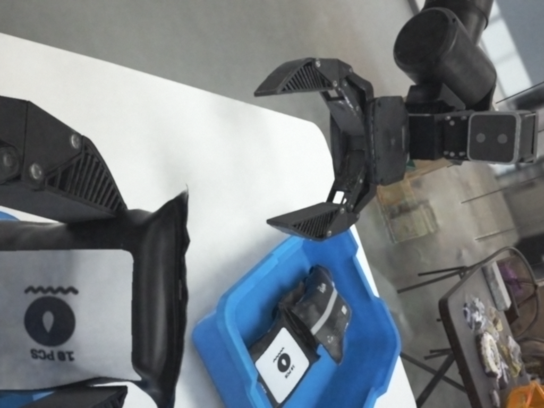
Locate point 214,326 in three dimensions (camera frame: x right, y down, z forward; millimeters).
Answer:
(-53, 114, 399)

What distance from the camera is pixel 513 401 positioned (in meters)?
1.234

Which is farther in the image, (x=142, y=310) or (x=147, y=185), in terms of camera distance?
(x=147, y=185)

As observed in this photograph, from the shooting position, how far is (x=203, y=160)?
1.796 ft

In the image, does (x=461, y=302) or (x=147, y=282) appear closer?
(x=147, y=282)

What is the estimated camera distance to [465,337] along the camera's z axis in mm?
1217

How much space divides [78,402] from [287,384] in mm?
356

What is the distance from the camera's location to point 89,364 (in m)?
0.155

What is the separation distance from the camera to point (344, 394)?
55.7 cm

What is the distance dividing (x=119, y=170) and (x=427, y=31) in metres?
0.352

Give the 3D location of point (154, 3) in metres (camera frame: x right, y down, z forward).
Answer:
(-0.514, -0.874, 1.878)

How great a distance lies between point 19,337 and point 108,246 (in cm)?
4.9

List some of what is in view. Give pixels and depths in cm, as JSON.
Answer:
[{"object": "black packet", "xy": [325, 305], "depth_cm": 53.5}]

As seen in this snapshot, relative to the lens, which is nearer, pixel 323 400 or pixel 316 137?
pixel 323 400

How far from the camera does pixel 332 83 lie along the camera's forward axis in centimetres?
34.3

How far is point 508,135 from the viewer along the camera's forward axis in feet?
1.113

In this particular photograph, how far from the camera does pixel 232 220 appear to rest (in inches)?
21.75
